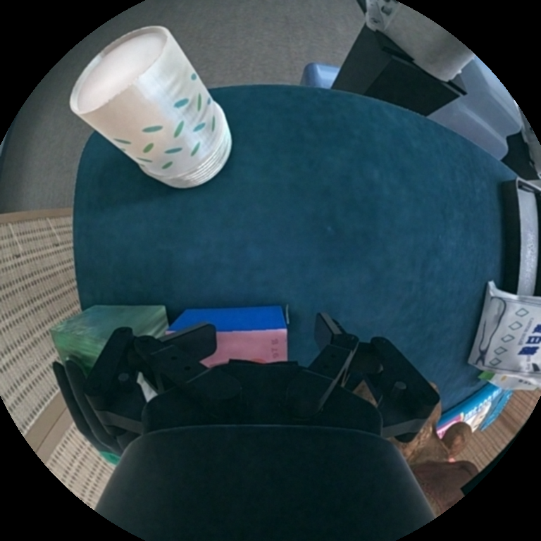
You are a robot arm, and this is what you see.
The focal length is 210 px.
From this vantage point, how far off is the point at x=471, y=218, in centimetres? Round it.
Close to 17 cm.

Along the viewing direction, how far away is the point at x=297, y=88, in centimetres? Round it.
Roughly 14 cm from the viewpoint.

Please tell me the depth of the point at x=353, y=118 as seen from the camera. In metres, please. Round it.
It's about 0.14 m away.

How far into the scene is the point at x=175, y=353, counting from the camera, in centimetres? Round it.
Looks like 7 cm.

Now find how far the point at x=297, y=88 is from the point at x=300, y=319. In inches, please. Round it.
The distance is about 9 in.

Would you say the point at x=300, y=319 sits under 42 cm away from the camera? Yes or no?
Yes.

